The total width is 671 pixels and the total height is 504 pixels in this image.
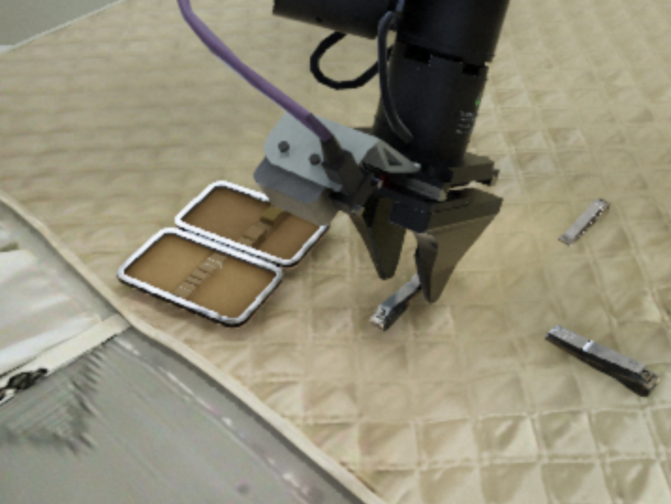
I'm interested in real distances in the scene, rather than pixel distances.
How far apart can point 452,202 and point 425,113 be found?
0.050m

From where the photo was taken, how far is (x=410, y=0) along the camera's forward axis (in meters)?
0.439

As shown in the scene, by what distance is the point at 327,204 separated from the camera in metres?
0.401

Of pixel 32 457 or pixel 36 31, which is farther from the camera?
pixel 36 31

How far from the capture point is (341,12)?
426mm

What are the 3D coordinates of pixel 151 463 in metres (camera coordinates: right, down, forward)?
(-0.106, 0.122, 0.474)

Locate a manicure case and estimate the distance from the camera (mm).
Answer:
[222, 277], 565 mm

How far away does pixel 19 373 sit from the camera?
526mm

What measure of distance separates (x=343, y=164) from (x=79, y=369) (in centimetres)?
25.4

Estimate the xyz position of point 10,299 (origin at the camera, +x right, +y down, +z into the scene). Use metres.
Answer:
(-0.226, 0.033, 0.575)

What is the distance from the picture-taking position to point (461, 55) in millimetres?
432

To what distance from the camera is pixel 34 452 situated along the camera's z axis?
1.586 ft

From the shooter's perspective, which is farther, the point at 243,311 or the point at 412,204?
the point at 243,311

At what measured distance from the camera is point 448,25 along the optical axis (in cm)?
42.7

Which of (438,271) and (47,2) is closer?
(438,271)

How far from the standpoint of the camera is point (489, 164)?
0.478 meters

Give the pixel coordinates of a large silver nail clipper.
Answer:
[641,377]

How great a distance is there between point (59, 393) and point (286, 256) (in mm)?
174

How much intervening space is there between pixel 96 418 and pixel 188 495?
0.083m
